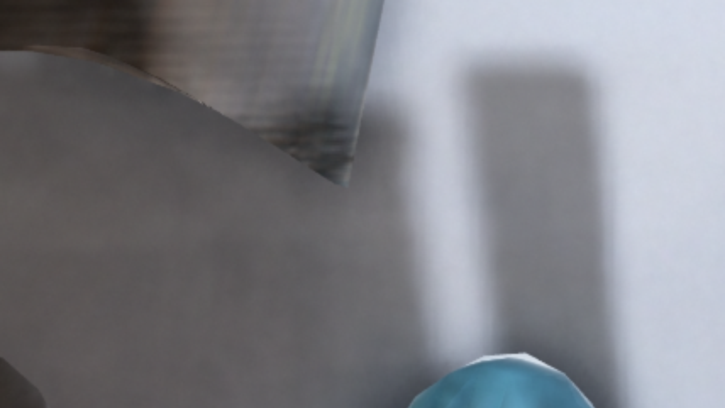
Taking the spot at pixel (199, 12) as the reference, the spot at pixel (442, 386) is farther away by 3.3 centimetres.
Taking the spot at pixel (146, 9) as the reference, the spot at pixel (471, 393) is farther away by 3.5 centimetres.
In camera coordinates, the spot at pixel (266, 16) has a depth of 14.3 centimetres.
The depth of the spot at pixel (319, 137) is 14.9 centimetres.
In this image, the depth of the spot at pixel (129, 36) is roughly 12.5 centimetres.
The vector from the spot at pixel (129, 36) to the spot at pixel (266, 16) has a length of 2.4 centimetres.
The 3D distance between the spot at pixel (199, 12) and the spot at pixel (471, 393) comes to 7.6 centimetres.
